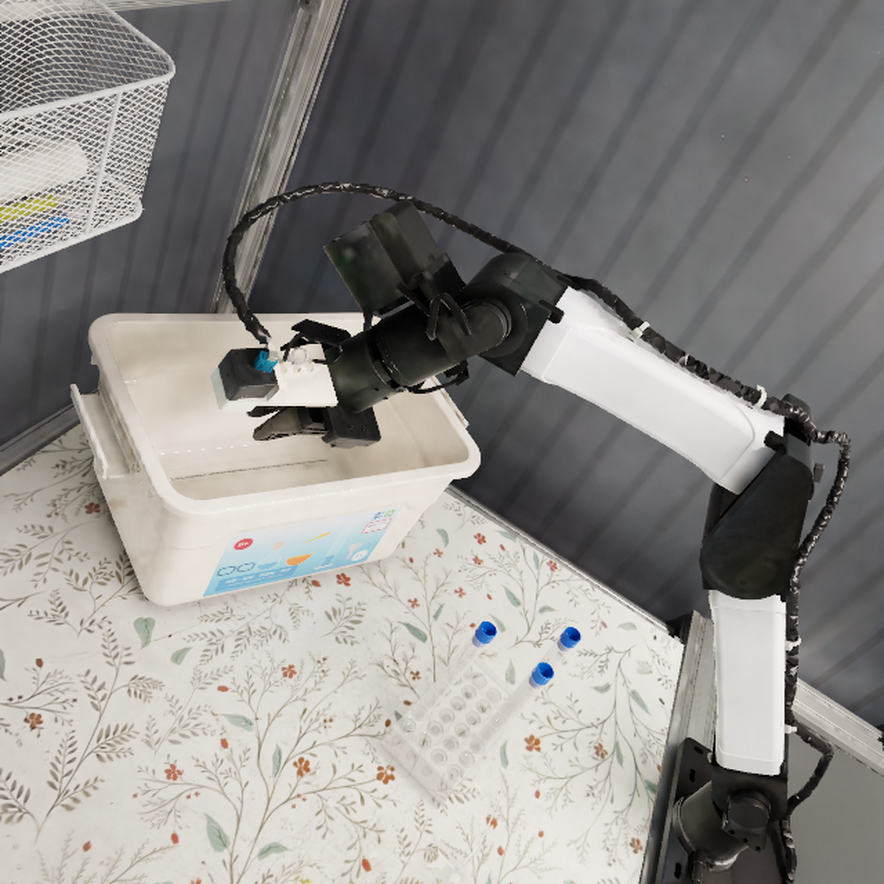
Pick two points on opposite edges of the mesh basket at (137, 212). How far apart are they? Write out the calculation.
Real size: about 14.8 cm
Opposite edges: (87, 4), (87, 238)
Size in the image = 238 - 4 = 234 px
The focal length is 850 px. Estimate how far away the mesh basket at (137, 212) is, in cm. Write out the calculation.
Depth = focal length * real size / size in the image = 850 * 14.8 / 234 = 53.8 cm
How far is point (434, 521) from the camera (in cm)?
100.5
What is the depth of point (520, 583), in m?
0.989
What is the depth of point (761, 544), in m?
0.594
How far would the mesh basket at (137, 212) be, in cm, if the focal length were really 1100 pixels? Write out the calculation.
Depth = focal length * real size / size in the image = 1100 * 14.8 / 234 = 69.6 cm
